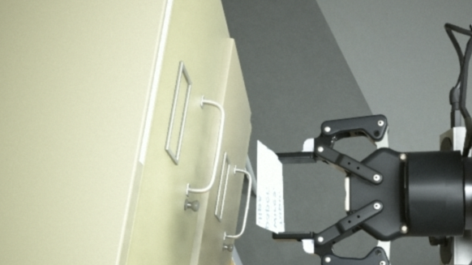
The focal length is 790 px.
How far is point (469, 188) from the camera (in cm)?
65.1
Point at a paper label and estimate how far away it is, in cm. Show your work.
Pixel: (274, 204)
Endpoints: (270, 149), (270, 230)
Apparent span = 230 - 149 = 81 px
Real span ≈ 7.1 cm
Depth = focal length × real span / apparent span = 790 × 7.1 / 81 = 69.2 cm
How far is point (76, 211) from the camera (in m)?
0.60
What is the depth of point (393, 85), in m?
2.36
